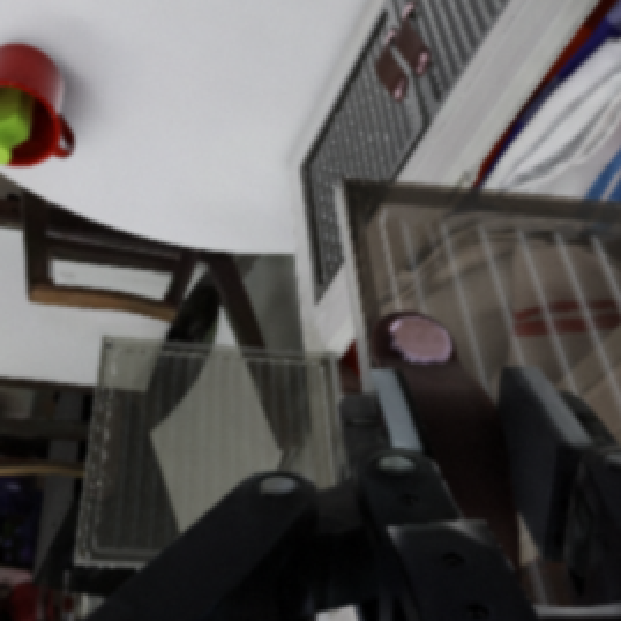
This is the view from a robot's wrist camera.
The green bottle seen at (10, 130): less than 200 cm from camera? Yes.
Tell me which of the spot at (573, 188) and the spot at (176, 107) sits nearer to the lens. The spot at (573, 188).
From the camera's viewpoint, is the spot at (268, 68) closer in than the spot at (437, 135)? No.
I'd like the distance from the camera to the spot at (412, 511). 11.1 cm.
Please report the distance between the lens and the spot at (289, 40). 84.2 cm.
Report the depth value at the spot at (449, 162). 58.2 cm.
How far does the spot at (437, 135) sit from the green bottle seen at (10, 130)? 40.4 cm.
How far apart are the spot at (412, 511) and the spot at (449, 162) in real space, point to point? 49.4 cm.
